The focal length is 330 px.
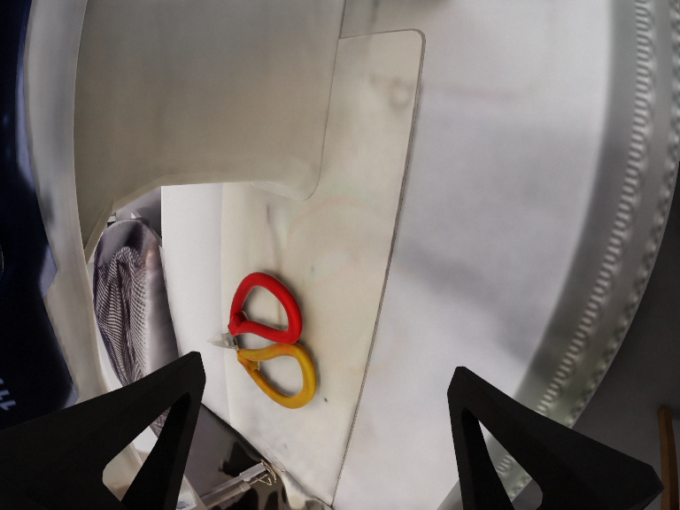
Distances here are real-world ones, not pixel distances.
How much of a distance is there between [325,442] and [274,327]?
9.9cm

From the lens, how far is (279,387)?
10.06 inches

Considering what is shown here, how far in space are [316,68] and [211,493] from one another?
375mm

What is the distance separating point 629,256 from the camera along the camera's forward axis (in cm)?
8.3

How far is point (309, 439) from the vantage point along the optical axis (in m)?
0.239

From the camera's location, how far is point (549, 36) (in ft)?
0.285

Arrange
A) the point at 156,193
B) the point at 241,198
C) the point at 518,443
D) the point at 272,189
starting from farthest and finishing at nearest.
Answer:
the point at 156,193 → the point at 241,198 → the point at 272,189 → the point at 518,443

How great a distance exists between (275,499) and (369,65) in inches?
15.95

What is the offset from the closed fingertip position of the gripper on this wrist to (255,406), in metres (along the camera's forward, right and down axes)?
(0.192, -0.081, 0.111)

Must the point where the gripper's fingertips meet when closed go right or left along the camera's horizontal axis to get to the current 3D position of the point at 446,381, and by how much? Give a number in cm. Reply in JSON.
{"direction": "right", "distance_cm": 5.6}

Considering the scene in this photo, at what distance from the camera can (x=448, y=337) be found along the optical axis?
0.467 ft

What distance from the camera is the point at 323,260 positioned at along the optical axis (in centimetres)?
19.2

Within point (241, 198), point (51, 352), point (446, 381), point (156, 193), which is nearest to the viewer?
point (51, 352)

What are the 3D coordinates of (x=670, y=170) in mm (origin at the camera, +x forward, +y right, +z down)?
(67, 111, -28)

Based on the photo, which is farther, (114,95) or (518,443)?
(114,95)

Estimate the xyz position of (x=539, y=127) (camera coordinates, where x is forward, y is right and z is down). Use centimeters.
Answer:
(10.0, 7.4, -4.7)

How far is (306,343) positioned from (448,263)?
0.120 m

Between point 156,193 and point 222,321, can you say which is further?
point 156,193

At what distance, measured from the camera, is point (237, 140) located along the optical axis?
0.143 m

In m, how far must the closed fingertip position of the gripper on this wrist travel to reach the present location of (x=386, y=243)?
0.075

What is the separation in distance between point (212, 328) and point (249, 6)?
1.026 ft

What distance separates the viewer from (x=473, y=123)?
118mm

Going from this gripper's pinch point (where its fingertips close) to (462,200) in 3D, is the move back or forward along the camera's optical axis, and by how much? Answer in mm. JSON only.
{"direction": "forward", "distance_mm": 22}

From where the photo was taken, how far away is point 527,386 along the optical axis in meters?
0.116

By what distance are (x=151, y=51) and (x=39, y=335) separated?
11.4 cm

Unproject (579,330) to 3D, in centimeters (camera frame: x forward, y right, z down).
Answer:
(9.9, 9.1, 2.9)

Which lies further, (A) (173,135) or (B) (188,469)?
(B) (188,469)
